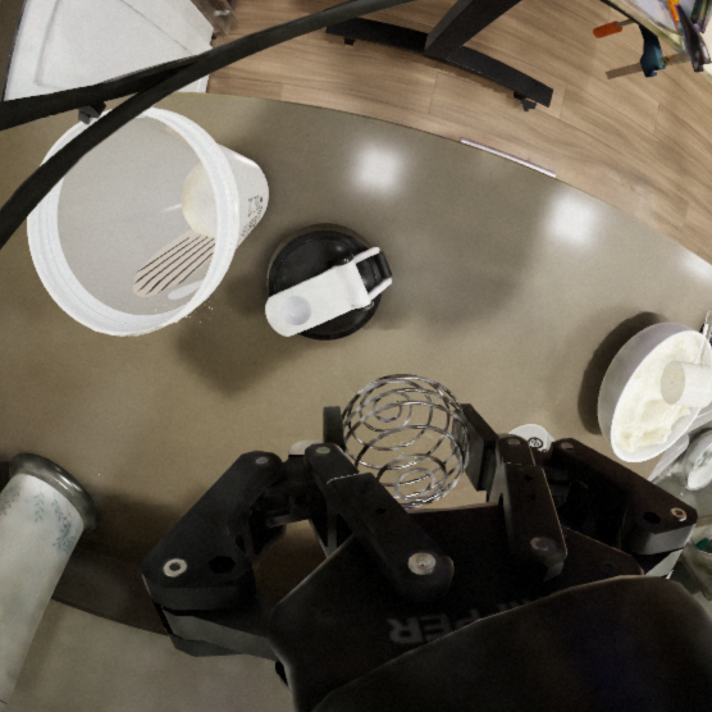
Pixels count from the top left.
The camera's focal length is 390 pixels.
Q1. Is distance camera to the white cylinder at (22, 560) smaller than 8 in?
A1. Nope.

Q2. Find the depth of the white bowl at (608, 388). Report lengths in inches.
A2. 13.4 in.

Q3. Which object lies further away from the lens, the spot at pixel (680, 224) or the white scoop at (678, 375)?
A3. The spot at pixel (680, 224).

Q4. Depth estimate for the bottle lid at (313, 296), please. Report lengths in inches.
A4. 11.1 in.

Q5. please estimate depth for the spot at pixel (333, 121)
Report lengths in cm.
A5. 26.9 cm.

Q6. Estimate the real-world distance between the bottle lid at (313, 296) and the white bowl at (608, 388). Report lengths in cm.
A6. 30.1 cm.

